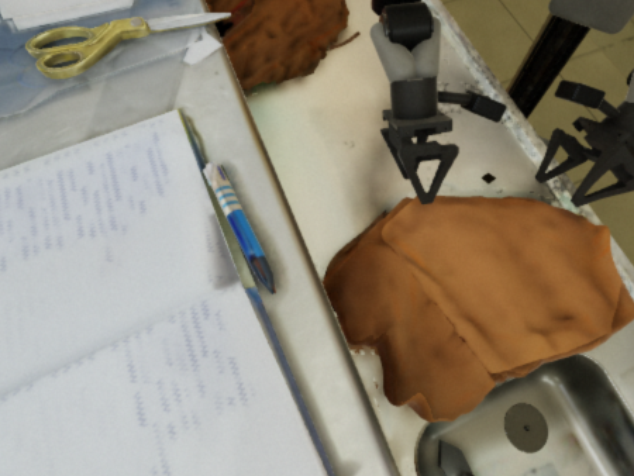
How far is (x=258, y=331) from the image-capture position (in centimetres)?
36.4

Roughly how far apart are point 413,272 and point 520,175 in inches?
13.05

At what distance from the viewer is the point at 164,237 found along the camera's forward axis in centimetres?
39.7

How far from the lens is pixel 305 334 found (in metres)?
0.371

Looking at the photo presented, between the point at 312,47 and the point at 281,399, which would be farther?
the point at 312,47

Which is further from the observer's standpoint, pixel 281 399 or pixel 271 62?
pixel 271 62

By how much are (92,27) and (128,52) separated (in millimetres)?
64

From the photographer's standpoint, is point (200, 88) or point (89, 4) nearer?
point (200, 88)

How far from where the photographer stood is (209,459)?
33.6 centimetres

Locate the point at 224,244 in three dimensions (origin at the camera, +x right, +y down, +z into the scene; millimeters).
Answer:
(-84, 4, 392)

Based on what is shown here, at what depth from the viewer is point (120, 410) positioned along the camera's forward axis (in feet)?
1.145

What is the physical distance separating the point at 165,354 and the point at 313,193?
1.226 feet

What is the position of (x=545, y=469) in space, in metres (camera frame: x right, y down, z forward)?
(0.341, 0.342, 0.622)

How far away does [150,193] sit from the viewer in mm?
414

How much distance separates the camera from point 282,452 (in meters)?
0.335

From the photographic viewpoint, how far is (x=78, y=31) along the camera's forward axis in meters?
0.484

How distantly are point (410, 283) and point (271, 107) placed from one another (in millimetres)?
427
